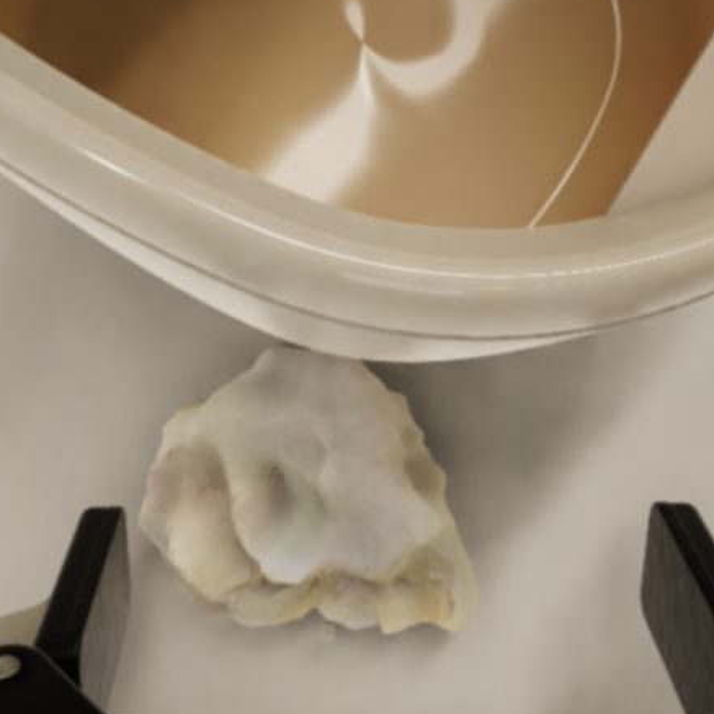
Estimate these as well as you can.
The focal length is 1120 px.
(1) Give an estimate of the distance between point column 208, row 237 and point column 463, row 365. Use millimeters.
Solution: Roughly 144mm.
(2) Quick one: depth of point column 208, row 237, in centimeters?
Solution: Estimated at 9.3cm.
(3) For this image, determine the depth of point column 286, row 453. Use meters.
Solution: The depth is 0.181m.
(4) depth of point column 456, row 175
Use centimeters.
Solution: That's 23.0cm.
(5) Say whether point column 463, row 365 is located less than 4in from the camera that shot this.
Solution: no
